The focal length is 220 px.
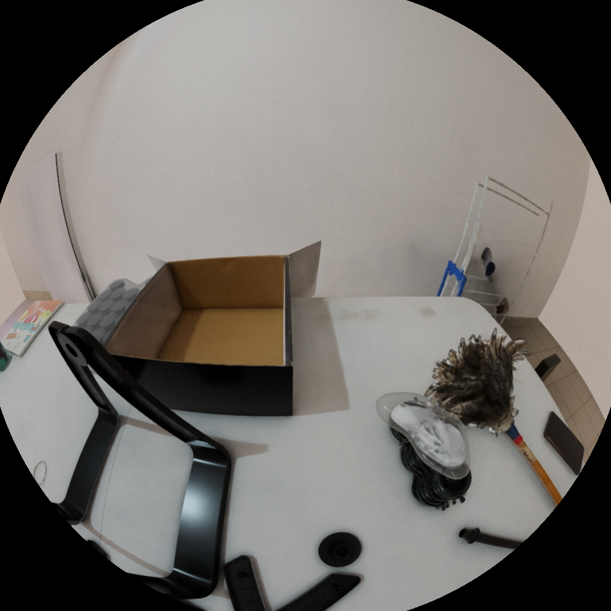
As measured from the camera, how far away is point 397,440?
265mm

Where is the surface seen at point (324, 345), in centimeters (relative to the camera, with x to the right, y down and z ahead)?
(3.7, 7.8, 42.5)

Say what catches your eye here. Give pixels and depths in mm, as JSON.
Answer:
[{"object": "colourful illustrated slab", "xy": [54, 304], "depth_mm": 447}, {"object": "black round cap", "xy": [331, 554], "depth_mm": 137}, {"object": "feather duster", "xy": [468, 375], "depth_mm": 275}]

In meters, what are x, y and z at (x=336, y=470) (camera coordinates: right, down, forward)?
(0.041, 0.218, 0.235)

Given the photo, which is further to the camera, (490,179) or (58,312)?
(490,179)

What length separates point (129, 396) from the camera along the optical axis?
17.3cm

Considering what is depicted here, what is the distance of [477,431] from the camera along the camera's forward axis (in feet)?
0.839

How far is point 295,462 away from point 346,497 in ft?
0.277

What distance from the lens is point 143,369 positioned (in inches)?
9.02

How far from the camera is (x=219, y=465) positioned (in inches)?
8.72

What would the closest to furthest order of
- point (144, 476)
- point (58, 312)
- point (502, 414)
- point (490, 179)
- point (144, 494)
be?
point (144, 494), point (144, 476), point (502, 414), point (58, 312), point (490, 179)

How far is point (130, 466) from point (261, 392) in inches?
9.83

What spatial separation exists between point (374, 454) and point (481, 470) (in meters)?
0.192

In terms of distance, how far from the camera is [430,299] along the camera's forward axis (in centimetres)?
57.6

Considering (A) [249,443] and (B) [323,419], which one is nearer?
(A) [249,443]

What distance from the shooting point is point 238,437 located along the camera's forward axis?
26.7 centimetres

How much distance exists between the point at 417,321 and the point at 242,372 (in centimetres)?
43.5

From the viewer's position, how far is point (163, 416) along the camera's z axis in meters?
0.193
